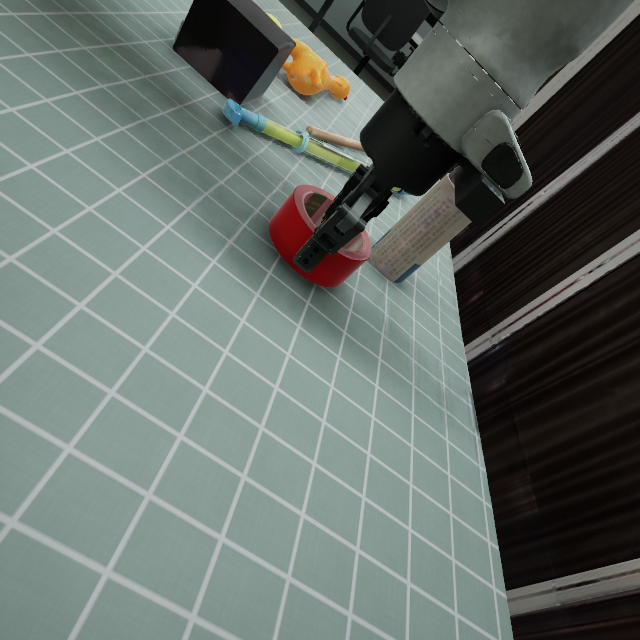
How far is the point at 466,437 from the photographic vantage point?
469 millimetres

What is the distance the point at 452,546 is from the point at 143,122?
19.26 inches

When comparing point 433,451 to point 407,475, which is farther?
point 433,451

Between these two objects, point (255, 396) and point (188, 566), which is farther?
point (255, 396)

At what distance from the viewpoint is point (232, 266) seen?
0.39 metres

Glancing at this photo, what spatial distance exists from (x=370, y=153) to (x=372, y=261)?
24.7 cm

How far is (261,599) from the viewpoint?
0.24m

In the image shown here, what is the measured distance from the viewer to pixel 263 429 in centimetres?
30.5

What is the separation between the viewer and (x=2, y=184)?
0.947 feet

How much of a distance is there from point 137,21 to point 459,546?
708mm

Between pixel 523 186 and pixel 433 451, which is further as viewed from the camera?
pixel 433 451

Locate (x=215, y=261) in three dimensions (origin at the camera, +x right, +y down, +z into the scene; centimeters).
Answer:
(-9.2, -5.2, 37.9)

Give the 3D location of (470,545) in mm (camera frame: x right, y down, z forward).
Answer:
(130, 195, 371)

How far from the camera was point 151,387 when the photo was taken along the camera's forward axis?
0.886ft

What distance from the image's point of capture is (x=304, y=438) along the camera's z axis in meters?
0.32

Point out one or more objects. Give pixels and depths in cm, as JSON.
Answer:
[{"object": "orange rubber chicken", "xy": [306, 65], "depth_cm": 76.3}, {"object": "black box", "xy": [237, 62], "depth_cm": 56.2}]

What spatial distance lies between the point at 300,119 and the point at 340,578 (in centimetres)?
68.0

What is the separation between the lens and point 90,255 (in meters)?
0.30
